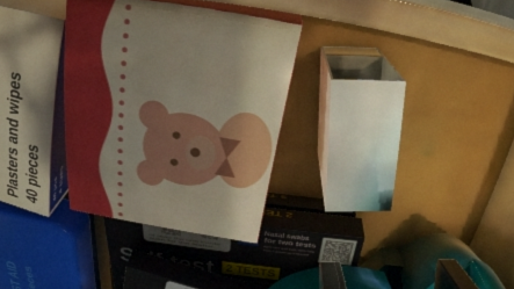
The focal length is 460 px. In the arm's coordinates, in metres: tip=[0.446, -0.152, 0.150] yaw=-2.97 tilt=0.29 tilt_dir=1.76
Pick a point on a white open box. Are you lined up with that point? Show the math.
White open box: at (359, 120)
Spot straight below the gripper: (361, 177)
Offset right in the picture ≈ -0.004 m
Offset up in the picture ≈ 0.032 m
Picture right, in the arm's axes = (cos(yaw), sin(yaw)) = (cos(-2.97), sin(-2.97)) = (-0.985, -0.171)
Picture up, in the arm's axes = (-sin(yaw), cos(yaw)) = (0.171, -0.985)
Move = offset right × picture right + offset up × picture up = -0.004 × (-0.985, -0.171) + 0.032 × (0.171, -0.985) = (0.009, -0.031) m
Goal = tip + move = (0.446, -0.152) + (0.009, -0.031) = (0.455, -0.183) m
Length of the move = √(0.009² + (-0.031)²) = 0.032 m
Lined up (within 0.02 m)? 0.032 ≥ 0.02, so no
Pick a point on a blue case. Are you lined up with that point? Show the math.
Blue case: at (20, 271)
Spot straight below the gripper: (361, 177)
Offset right in the picture ≈ -0.240 m
Offset up in the picture ≈ -0.092 m
Picture right, in the arm's axes = (cos(yaw), sin(yaw)) = (cos(-2.97), sin(-2.97)) = (-0.985, -0.171)
Picture up, in the arm's axes = (-sin(yaw), cos(yaw)) = (0.171, -0.985)
Move = offset right × picture right + offset up × picture up = -0.240 × (-0.985, -0.171) + (-0.092) × (0.171, -0.985) = (0.221, 0.132) m
Goal = tip + move = (0.446, -0.152) + (0.221, 0.132) = (0.667, -0.020) m
Length of the move = √(0.221² + 0.132²) = 0.257 m
Lined up (within 0.02 m)? 0.257 ≥ 0.02, so no
